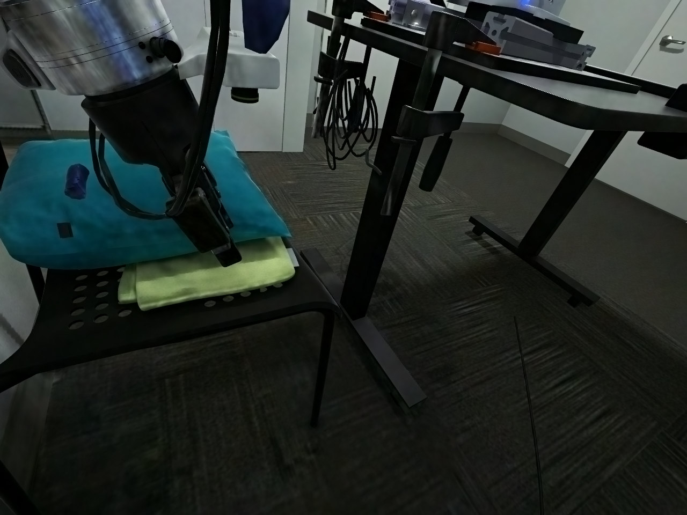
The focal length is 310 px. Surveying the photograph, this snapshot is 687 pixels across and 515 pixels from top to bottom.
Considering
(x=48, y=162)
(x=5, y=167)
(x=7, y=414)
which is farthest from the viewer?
(x=7, y=414)

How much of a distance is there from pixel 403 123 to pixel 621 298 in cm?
149.3

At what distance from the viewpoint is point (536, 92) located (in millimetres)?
300

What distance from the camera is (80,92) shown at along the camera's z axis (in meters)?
0.195

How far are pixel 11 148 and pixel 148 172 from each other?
1.651 m

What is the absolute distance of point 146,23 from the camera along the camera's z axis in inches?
7.59

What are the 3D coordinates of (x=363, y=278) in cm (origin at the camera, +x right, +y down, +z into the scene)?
(5.0, 5.2, 76.6)

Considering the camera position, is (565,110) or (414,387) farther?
(414,387)

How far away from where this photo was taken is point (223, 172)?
447mm

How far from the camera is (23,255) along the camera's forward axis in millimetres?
310

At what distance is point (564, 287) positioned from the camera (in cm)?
120.5

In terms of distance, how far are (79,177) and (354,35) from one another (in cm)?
46.4

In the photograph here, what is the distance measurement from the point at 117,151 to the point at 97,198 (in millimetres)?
153

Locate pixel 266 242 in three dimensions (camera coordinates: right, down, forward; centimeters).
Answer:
(-11.5, -2.2, 46.3)

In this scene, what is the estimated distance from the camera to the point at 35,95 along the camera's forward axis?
133.9cm

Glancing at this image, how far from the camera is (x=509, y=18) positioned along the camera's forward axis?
38.9cm

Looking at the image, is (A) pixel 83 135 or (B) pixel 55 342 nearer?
(B) pixel 55 342

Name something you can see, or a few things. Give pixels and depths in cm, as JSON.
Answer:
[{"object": "black chair", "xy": [195, 321], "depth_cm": 35.9}]
